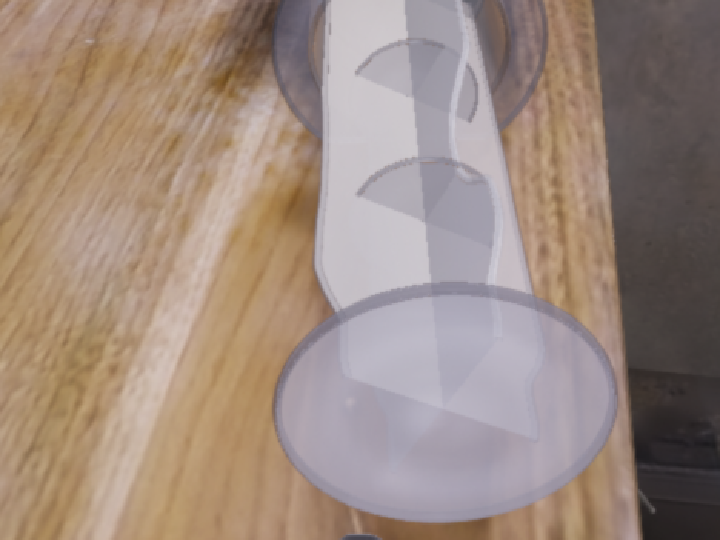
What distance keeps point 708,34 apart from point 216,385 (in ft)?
3.29

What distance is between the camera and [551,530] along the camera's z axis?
0.21 m

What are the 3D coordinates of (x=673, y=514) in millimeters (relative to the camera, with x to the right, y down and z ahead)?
(386, 302, 1248)

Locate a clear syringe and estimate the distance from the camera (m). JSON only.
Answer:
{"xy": [425, 410], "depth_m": 0.150}

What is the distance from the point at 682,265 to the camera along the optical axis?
131.0 cm

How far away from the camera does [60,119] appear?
0.33m

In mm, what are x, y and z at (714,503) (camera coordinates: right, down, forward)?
(440, 291, 1260)

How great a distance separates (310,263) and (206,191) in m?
0.05

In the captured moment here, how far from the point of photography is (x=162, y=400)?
23.6cm

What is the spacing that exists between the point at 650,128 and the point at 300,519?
106.5 cm

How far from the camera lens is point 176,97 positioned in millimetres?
342

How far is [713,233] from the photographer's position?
4.172 feet

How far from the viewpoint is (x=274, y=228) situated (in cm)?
28.6

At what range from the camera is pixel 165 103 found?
339 millimetres

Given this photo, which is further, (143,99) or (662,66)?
(662,66)

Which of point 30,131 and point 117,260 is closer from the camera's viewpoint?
point 117,260

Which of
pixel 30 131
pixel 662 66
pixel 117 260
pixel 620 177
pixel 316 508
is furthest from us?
pixel 620 177

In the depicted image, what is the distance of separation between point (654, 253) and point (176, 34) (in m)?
1.03
